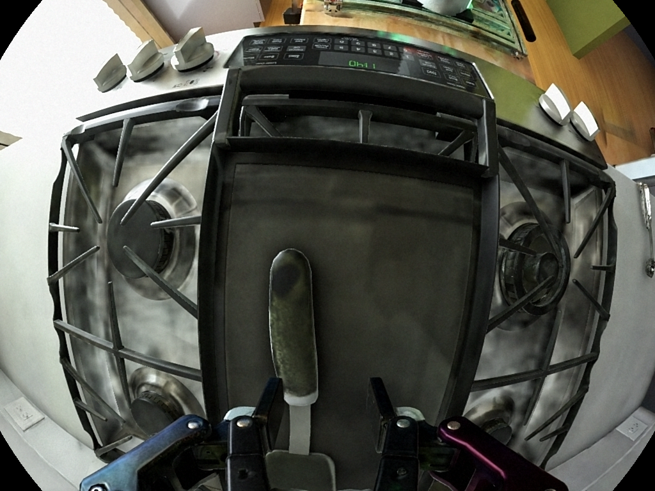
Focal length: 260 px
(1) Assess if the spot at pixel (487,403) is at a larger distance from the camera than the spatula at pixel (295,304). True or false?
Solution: true
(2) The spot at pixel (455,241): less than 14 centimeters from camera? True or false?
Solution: false
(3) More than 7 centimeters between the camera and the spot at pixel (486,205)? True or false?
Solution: true
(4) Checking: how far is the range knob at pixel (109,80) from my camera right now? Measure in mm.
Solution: 197 millimeters
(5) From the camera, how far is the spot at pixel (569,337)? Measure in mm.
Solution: 256 millimeters
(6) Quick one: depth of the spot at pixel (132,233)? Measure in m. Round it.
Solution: 0.23 meters
